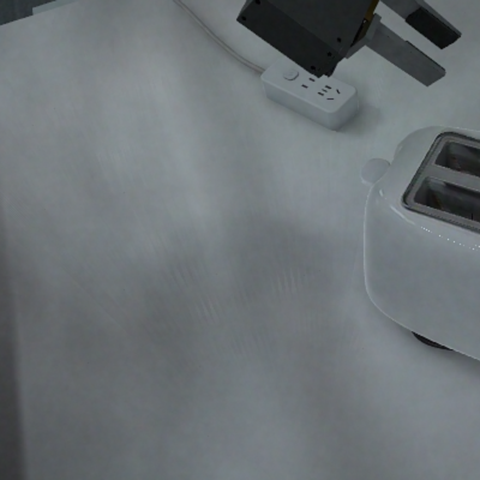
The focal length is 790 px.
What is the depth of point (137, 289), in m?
0.813
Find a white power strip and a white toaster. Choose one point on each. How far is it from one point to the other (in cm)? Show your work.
White power strip: pixel (288, 87), depth ≈ 91.2 cm
White toaster: pixel (457, 234), depth ≈ 59.0 cm
Difference in the image plane ≈ 21.0 cm
Depth difference = 91.2 - 59.0 = 32.2 cm
Straight-line distance = sqrt(difference in the image plane^2 + depth difference^2) = sqrt(21.0^2 + 32.2^2) = 38.4 cm
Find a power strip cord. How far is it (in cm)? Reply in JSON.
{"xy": [191, 15], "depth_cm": 104.7}
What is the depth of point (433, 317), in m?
0.663
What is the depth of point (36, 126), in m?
0.992
